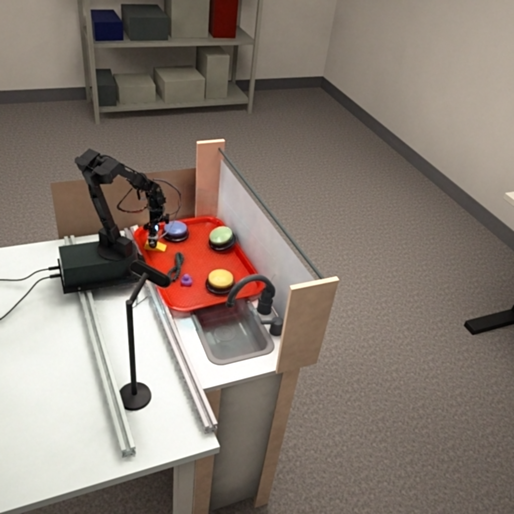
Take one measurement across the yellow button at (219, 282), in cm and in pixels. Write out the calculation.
Real size ≈ 8.3 cm
Edge pixels: (212, 293), (228, 271)
Size in the image = sqrt((228 - 212)^2 + (293 - 271)^2) = 27 px
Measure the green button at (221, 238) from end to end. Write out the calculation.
Real size ≈ 8.4 cm
Edge pixels: (209, 238), (235, 238)
Size in the image = 235 - 209 = 26 px
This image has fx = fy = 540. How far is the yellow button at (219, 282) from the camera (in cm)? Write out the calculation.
Distance from the camera = focal length * real size / size in the image = 540 * 8.3 / 27 = 166.0 cm
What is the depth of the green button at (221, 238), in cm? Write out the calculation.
Distance from the camera = focal length * real size / size in the image = 540 * 8.4 / 26 = 174.5 cm
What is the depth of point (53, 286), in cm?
153.3
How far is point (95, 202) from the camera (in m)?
1.370
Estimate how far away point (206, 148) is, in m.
1.674
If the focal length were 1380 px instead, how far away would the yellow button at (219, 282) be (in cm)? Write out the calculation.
Distance from the camera = focal length * real size / size in the image = 1380 * 8.3 / 27 = 424.2 cm
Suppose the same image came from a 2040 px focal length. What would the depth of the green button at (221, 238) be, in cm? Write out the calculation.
Distance from the camera = focal length * real size / size in the image = 2040 * 8.4 / 26 = 659.1 cm
